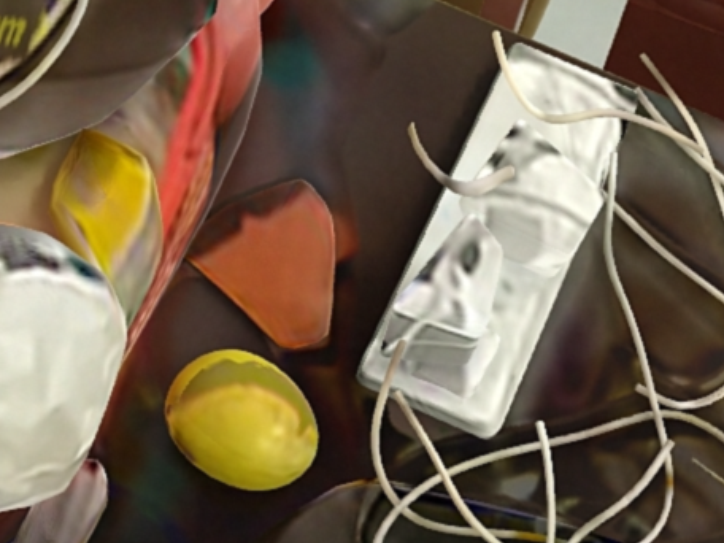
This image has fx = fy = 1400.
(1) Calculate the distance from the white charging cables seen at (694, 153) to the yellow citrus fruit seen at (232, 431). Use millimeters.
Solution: Looks like 324 mm.
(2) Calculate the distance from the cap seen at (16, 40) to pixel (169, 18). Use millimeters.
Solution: Looks like 76 mm.
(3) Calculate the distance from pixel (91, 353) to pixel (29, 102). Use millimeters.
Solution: Looks like 131 mm.
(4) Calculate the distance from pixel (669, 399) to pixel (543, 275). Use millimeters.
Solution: Looks like 97 mm.
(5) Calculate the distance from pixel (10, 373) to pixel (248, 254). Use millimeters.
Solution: Looks like 220 mm.
